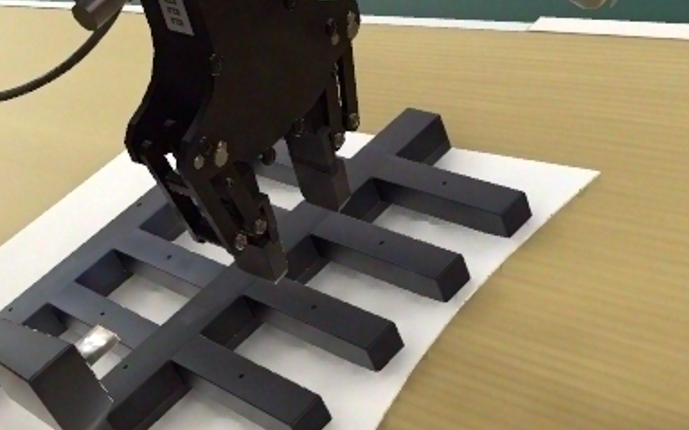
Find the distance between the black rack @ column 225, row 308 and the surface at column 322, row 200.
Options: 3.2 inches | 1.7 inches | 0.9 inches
3.2 inches

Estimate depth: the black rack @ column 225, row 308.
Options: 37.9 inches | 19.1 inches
19.1 inches

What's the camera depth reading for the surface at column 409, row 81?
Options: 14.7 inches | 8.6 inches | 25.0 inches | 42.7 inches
25.0 inches

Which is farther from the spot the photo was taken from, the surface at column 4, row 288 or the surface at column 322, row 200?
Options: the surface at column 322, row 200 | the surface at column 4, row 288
the surface at column 4, row 288

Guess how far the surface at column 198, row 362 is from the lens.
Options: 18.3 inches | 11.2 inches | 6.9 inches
18.3 inches

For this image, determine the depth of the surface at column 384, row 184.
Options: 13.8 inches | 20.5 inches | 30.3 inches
20.5 inches

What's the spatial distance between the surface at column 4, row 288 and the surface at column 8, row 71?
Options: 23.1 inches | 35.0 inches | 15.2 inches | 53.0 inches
15.2 inches

